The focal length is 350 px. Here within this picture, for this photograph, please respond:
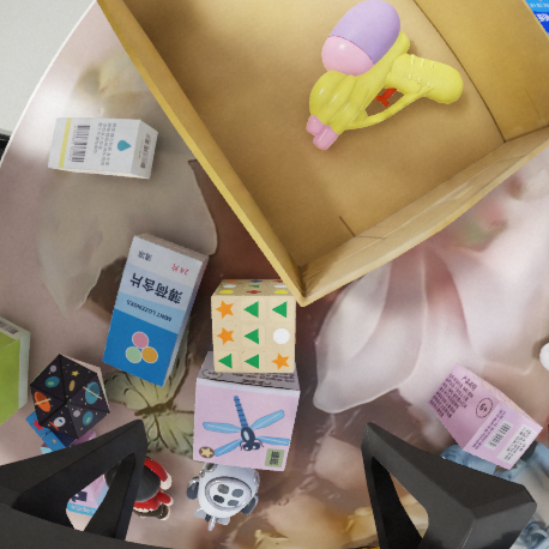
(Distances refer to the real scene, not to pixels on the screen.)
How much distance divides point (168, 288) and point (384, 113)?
0.188 m

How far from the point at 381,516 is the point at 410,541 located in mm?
14

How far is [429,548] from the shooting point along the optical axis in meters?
0.063

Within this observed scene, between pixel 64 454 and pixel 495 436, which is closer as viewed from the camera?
pixel 64 454

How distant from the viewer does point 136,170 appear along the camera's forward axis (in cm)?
20.5

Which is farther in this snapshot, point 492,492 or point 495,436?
point 495,436

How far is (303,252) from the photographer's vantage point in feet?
0.802

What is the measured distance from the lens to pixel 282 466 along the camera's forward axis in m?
0.226

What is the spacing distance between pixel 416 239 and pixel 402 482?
0.098 m

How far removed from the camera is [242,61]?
0.219 m

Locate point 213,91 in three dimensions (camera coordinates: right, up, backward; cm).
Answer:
(-4.2, 12.9, -22.2)

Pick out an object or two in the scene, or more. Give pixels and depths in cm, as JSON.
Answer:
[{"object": "wooden puzzle cube", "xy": [248, 318], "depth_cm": 20.1}, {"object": "blue medicine box", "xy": [149, 336], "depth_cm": 22.9}, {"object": "yellow purple water pistol", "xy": [374, 54], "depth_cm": 18.7}]

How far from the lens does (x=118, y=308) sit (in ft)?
0.740

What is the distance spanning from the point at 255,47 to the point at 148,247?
16.2cm

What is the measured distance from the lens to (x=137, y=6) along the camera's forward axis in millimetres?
206

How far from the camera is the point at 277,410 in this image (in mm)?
217

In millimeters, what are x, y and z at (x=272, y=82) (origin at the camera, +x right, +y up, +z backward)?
(-1, 136, -222)

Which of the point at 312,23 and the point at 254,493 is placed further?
the point at 254,493
